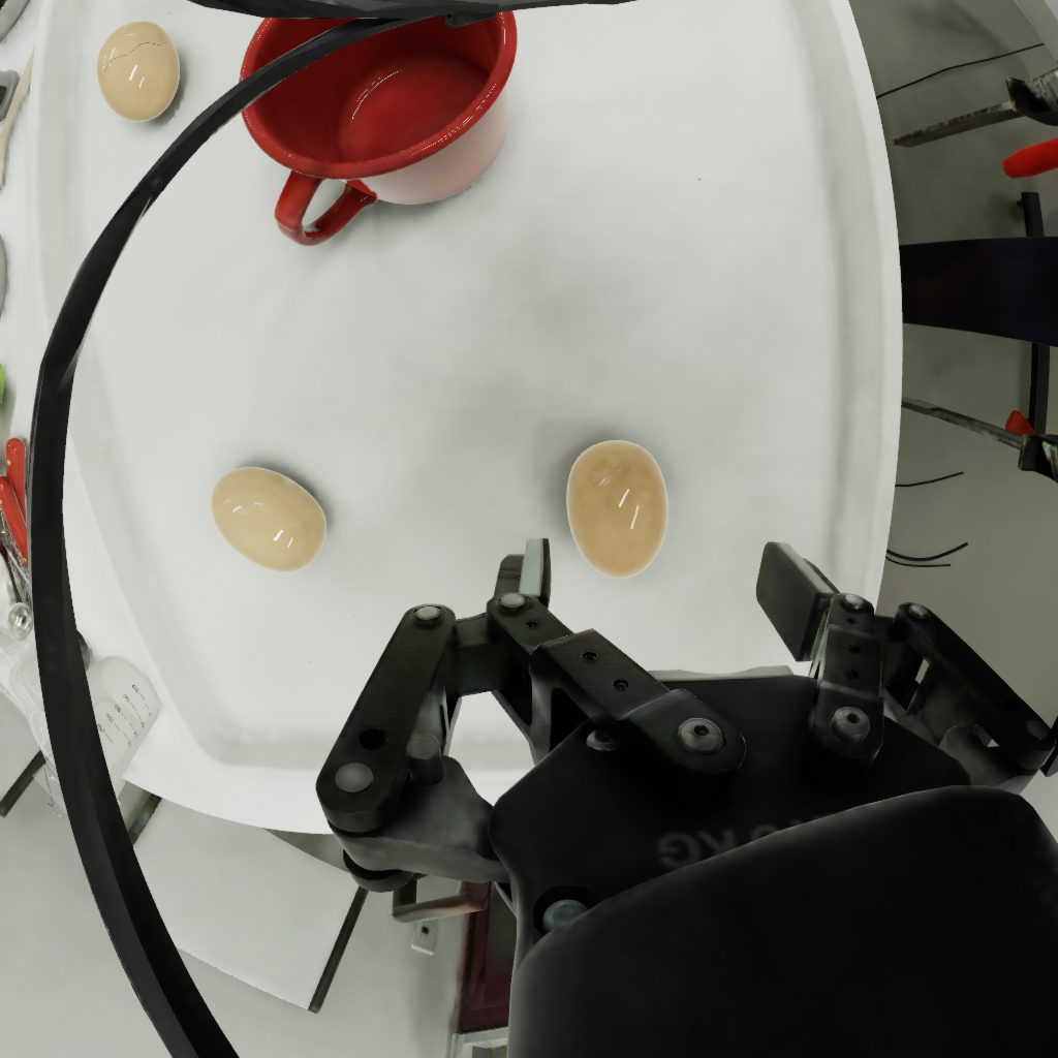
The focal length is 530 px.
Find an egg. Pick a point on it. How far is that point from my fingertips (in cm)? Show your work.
Where the fingertips would meet: at (654, 557), depth ≈ 16.9 cm
Egg: at (626, 506), depth ≈ 20.6 cm
Forward = object depth - fingertip depth = 20.6 - 16.9 = 3.7 cm
Right of the fingertips ≈ -0.2 cm
Down from the fingertips ≈ -1.8 cm
Total distance = √(forward² + right² + down²) = √(3.7² + (-0.2)² + (-1.8)²) = 4.1 cm
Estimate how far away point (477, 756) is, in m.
0.300
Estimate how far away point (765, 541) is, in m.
0.259
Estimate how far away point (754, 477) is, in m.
0.245
